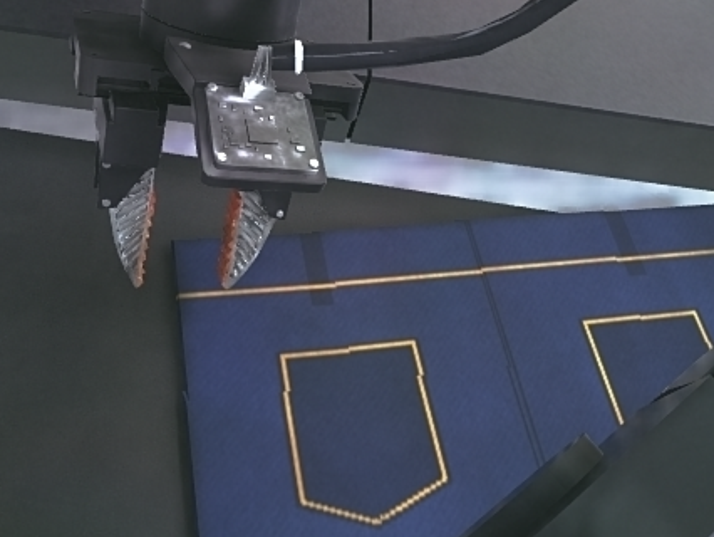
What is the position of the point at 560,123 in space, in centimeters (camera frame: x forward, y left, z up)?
(45.0, -10.6, 7.6)

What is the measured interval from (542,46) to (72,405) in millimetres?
296

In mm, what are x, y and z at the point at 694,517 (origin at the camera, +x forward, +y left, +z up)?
(143, -55, -40)

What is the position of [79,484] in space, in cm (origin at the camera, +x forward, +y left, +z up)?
(33.6, 10.9, -8.5)

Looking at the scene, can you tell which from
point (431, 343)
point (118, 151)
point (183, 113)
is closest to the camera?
point (118, 151)

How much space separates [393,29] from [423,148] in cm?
6.8

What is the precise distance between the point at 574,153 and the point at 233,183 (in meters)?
0.276

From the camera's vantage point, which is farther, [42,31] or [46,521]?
[42,31]

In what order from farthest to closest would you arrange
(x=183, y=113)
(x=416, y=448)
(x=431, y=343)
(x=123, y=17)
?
(x=183, y=113)
(x=431, y=343)
(x=416, y=448)
(x=123, y=17)

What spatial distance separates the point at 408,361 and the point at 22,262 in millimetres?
178

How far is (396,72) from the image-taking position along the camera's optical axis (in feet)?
1.387

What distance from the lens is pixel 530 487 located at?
0.157 meters

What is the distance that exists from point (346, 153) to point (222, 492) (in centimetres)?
19.8

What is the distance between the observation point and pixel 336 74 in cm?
32.0

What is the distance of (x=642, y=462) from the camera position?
0.146m

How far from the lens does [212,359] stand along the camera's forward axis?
367mm

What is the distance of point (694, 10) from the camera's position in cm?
49.5

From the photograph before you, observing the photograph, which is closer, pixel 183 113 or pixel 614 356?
pixel 614 356

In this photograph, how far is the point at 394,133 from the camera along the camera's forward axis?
45.8 cm

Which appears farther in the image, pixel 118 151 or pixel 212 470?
pixel 212 470

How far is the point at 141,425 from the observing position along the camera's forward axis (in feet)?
1.157

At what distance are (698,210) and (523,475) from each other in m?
0.191

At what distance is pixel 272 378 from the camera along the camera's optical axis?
36.9 cm
